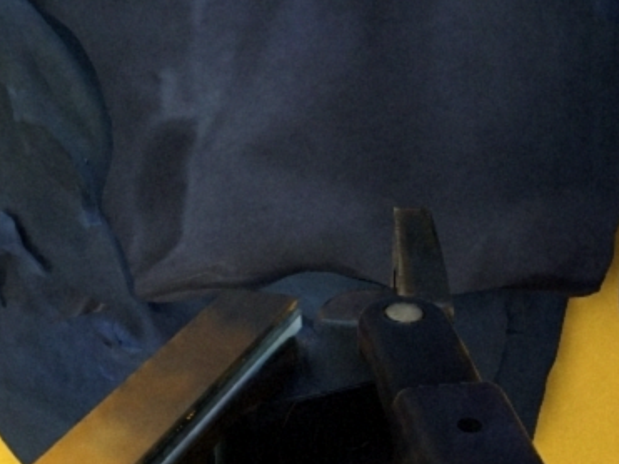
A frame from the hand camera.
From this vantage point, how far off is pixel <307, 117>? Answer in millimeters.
200 mm
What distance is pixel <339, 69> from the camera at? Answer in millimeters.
192 mm
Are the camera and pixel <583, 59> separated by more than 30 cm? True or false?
false
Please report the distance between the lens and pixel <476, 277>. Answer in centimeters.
20.4 cm
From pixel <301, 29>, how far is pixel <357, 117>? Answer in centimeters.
2.1 cm
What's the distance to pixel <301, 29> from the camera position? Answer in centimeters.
19.2 cm
